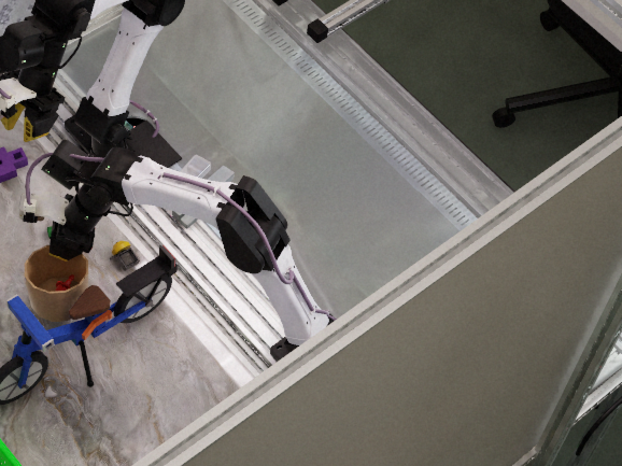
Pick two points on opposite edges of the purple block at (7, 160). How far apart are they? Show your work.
Actual size: about 6.2 cm
Endpoints: (2, 147), (14, 177)
Size in pixels = sqrt((14 - 2)^2 + (177 - 147)^2) = 32 px
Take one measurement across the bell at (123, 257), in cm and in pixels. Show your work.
Actual size: about 5.2 cm
Endpoints: (115, 243), (129, 269)
Size in pixels = sqrt((129 - 115)^2 + (269 - 243)^2) = 30 px
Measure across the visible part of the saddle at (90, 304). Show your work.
Actual size: about 6.3 cm
Endpoints: (76, 319), (103, 292)
Size in pixels = sqrt((103 - 76)^2 + (319 - 292)^2) = 38 px
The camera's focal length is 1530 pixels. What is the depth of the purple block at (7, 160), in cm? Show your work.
Depth = focal length * actual size / size in pixels = 1530 * 6.2 / 32 = 296.4 cm
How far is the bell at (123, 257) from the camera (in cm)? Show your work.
Depth = focal length * actual size / size in pixels = 1530 * 5.2 / 30 = 265.2 cm
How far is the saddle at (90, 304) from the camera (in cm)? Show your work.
Depth = focal length * actual size / size in pixels = 1530 * 6.3 / 38 = 253.7 cm
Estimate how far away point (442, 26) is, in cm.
410.6
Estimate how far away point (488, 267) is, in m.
1.684
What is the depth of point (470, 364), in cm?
193.4
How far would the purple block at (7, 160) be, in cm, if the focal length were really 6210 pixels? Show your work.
Depth = focal length * actual size / size in pixels = 6210 * 6.2 / 32 = 1203.2 cm
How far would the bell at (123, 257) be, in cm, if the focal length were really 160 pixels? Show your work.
Depth = focal length * actual size / size in pixels = 160 * 5.2 / 30 = 27.7 cm
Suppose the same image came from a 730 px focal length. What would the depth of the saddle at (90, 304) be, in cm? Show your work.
Depth = focal length * actual size / size in pixels = 730 * 6.3 / 38 = 121.0 cm
